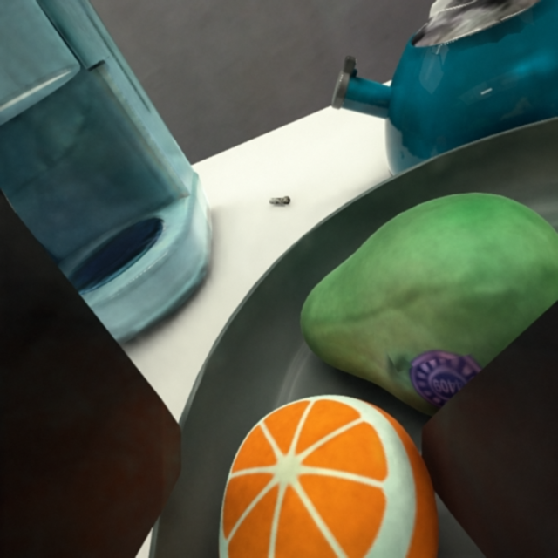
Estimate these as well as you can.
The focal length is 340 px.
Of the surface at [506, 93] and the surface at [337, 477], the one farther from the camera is the surface at [506, 93].
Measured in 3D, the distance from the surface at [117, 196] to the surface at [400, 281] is 26.5 cm.
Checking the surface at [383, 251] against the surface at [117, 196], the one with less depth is the surface at [383, 251].
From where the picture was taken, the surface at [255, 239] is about 26.7 cm away.
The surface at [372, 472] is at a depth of 7.3 cm.
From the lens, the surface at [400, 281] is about 8.9 cm away.
